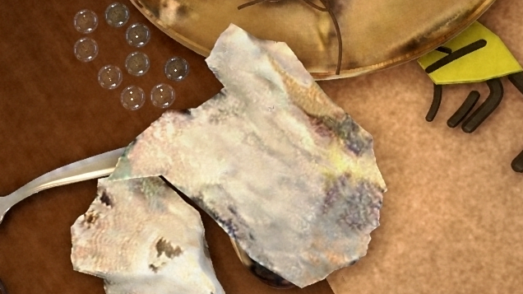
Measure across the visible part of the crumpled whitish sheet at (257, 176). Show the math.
True size: about 10.8 cm
Opposite edges: (227, 233), (312, 76)
Size in pixels = sqrt((312 - 227)^2 + (233 - 76)^2) = 179 px
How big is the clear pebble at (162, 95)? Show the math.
True size: about 1.7 cm
Opposite edges: (162, 82), (162, 108)
Size in pixels = 108 - 82 = 26 px
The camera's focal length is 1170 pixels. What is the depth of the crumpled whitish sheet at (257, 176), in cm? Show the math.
Depth = focal length * true size / size in pixels = 1170 * 10.8 / 179 = 70.6 cm
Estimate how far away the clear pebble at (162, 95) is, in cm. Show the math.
Depth = focal length * true size / size in pixels = 1170 * 1.7 / 26 = 76.5 cm
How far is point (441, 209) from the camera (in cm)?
73.3
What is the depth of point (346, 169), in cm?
70.4
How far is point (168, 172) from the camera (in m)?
0.735
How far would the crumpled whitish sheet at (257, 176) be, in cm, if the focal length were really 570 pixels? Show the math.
Depth = focal length * true size / size in pixels = 570 * 10.8 / 179 = 34.4 cm
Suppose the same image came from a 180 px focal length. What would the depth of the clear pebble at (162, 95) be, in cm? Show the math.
Depth = focal length * true size / size in pixels = 180 * 1.7 / 26 = 11.8 cm
